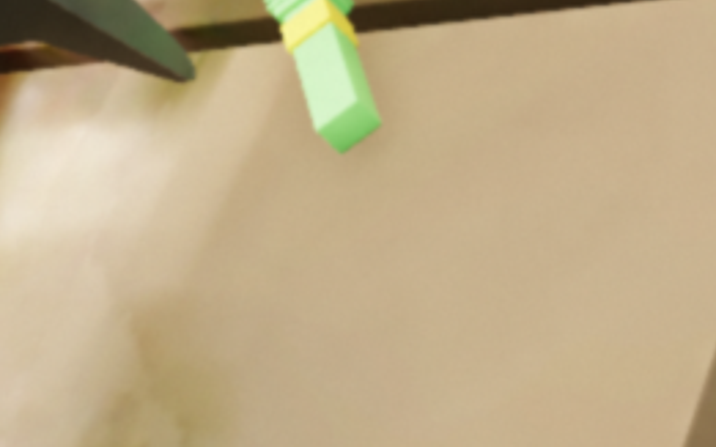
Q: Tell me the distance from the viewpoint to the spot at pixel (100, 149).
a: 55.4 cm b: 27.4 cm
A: b
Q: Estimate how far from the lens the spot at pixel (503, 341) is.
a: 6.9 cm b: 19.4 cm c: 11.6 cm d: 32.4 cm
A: b
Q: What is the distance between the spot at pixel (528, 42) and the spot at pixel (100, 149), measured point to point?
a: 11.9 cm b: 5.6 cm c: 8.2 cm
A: c
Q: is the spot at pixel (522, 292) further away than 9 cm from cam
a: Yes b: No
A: a
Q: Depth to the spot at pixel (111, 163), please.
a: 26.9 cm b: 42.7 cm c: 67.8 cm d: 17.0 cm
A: a
